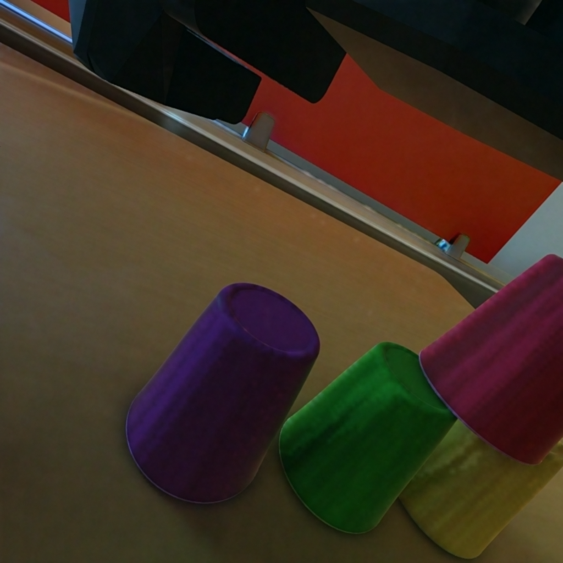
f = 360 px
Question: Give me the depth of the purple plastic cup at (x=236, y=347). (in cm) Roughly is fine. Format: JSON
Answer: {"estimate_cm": 14}

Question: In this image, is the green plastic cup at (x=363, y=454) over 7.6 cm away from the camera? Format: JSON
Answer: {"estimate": true}

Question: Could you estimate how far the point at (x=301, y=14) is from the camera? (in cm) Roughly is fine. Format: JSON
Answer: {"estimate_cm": 10}

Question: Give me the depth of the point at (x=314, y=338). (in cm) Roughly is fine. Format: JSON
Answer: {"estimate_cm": 16}

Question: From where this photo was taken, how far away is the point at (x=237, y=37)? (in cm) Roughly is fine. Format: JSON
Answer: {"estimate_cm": 9}

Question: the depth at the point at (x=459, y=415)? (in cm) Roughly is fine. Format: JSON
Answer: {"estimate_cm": 17}

